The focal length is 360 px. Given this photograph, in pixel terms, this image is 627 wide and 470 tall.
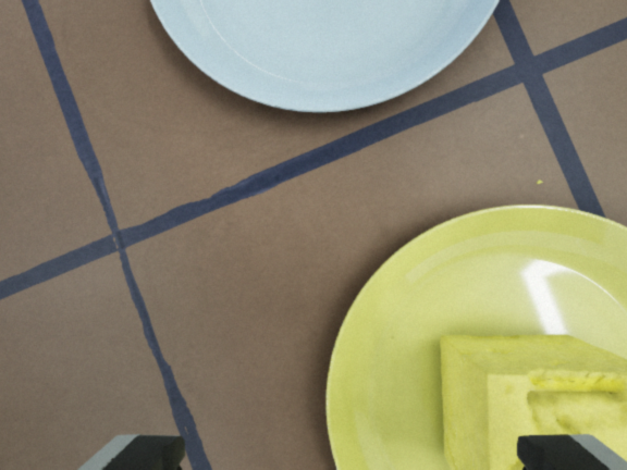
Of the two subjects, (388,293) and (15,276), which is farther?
(15,276)

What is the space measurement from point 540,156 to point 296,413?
18.5cm

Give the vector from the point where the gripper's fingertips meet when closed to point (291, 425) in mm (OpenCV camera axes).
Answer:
(-20, 48, 107)

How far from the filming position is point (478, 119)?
187 millimetres

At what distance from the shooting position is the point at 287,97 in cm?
18.2

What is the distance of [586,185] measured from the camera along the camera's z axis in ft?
0.594

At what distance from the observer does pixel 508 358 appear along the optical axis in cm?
13.9

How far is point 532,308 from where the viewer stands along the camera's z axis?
0.586ft

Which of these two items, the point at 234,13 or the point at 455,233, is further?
the point at 234,13

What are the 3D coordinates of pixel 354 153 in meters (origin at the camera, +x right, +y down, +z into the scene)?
(0.022, -0.043, 0.192)

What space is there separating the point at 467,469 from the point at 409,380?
0.046m

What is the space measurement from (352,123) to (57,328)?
19.8 cm

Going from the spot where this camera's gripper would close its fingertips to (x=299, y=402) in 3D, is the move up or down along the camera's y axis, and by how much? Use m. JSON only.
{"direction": "down", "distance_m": 0.035}

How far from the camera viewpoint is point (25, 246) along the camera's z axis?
0.208 metres

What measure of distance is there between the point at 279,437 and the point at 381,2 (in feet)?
0.773

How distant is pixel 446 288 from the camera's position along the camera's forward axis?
18.3 centimetres

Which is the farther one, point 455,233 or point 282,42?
point 282,42

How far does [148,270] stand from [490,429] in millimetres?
176

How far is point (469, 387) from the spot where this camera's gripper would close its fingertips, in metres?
0.075

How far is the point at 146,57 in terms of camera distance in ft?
0.669

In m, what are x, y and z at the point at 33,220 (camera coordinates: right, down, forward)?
(-0.157, -0.008, 0.208)

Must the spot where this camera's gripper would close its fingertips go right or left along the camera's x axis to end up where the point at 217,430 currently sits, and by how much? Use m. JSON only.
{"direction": "left", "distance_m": 0.059}

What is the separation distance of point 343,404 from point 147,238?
135mm

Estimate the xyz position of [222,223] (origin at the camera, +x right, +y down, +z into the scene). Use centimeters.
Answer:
(-4.9, -0.6, 19.8)

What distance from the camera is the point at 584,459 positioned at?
6.8 cm
